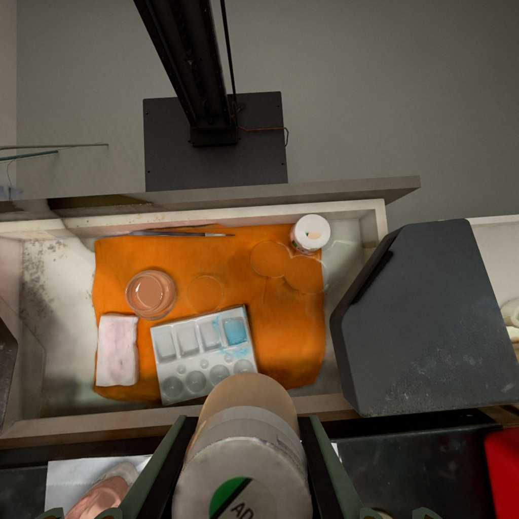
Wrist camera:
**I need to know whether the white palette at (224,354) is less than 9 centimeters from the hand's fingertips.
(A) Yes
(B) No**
(B) No

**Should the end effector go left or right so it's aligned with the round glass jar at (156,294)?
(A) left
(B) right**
(A) left

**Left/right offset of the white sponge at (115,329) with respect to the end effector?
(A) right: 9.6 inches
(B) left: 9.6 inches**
(B) left: 9.6 inches

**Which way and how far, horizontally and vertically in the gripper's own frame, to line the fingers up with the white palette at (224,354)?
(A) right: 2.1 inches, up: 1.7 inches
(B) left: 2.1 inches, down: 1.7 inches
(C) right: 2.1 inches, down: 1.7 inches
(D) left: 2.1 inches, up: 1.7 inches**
(B) left: 2.1 inches, down: 1.7 inches

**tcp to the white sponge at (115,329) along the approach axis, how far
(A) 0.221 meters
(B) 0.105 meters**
(A) 0.221 meters

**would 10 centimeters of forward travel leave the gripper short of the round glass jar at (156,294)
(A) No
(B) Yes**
(B) Yes

